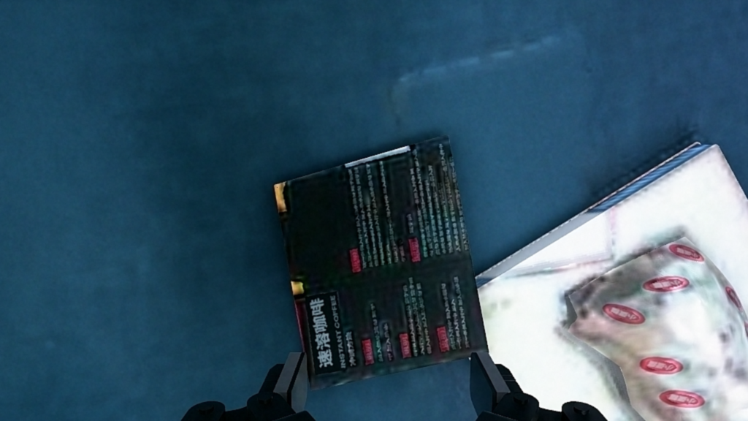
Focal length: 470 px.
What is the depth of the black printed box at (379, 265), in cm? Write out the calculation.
Actual span ≈ 13.7 cm
Edges: (360, 159), (399, 371)
Span in the image = √((399 − 360)² + (371 − 159)²) = 216 px
Distance = focal length × actual span / span in the image = 470 × 13.7 / 216 = 29.8 cm
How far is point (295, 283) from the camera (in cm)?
30.7
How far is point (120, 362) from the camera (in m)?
0.339
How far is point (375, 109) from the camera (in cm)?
31.4
